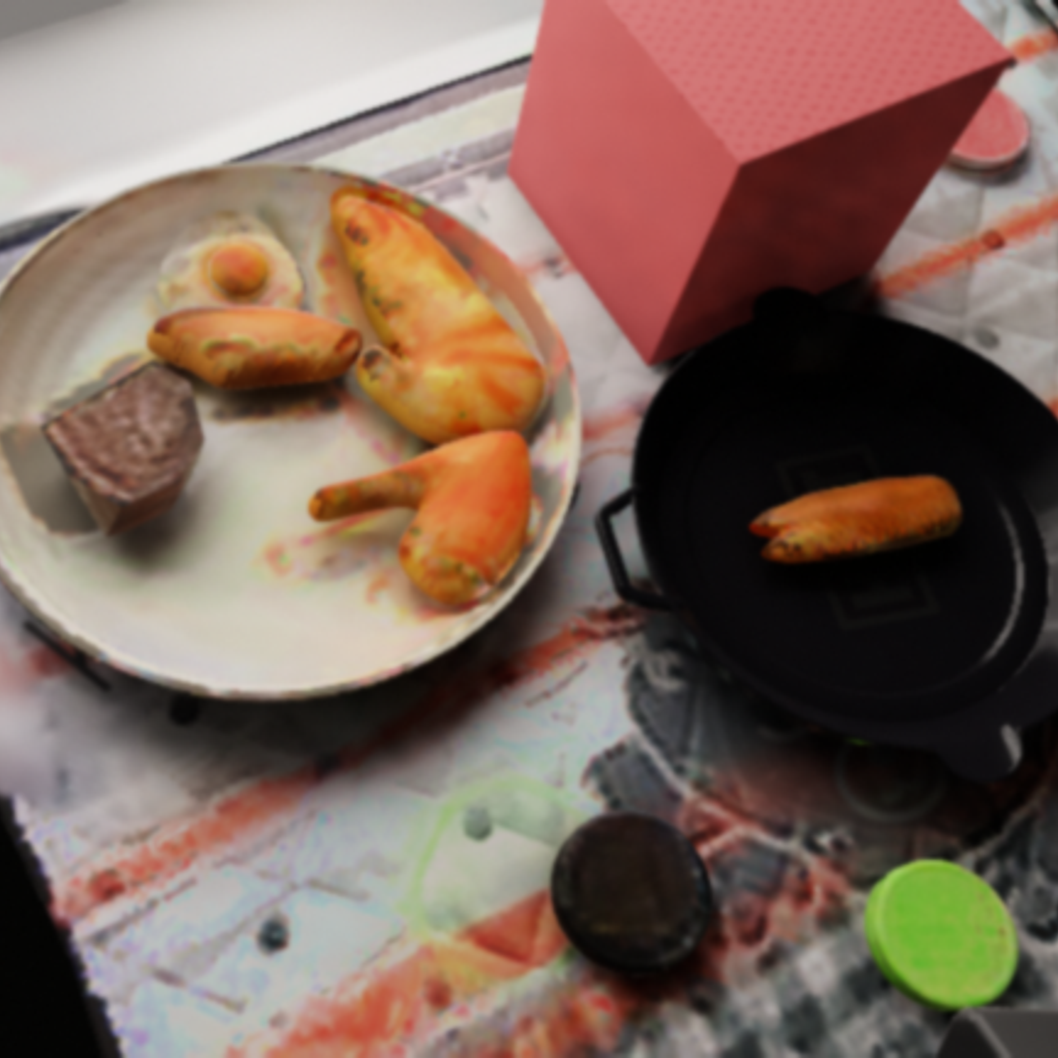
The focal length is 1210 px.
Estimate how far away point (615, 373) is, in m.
0.421
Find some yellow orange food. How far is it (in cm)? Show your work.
Position in the image: (412, 295)
Edge pixels: (355, 371), (470, 277)
Apparent span = √((470 − 355)² + (371 − 277)²) = 149 px
True span ≈ 5.0 cm
Depth = focal length × true span ÷ apparent span = 1210 × 5.0 ÷ 149 = 40.6 cm
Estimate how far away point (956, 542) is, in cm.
39.1
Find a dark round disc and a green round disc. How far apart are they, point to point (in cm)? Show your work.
Dark round disc: at (611, 902), depth ≈ 33.3 cm
Green round disc: at (975, 956), depth ≈ 33.1 cm
Gap across the image ≈ 10.0 cm
Depth gap = 33.3 − 33.1 = 0.2 cm
Straight-line distance = √(gap across the image² + depth gap²) = √(10.0² + 0.2²) = 10.0 cm
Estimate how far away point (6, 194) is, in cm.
47.2
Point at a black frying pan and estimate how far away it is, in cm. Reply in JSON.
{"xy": [966, 598], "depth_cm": 38.2}
